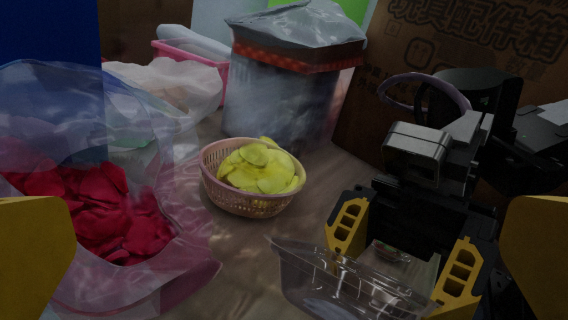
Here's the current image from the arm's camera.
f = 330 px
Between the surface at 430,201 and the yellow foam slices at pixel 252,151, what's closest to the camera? surface at 430,201
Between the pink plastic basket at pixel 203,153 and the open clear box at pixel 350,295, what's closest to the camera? open clear box
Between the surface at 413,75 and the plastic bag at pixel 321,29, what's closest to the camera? surface at 413,75
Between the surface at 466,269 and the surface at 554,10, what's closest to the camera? surface at 466,269
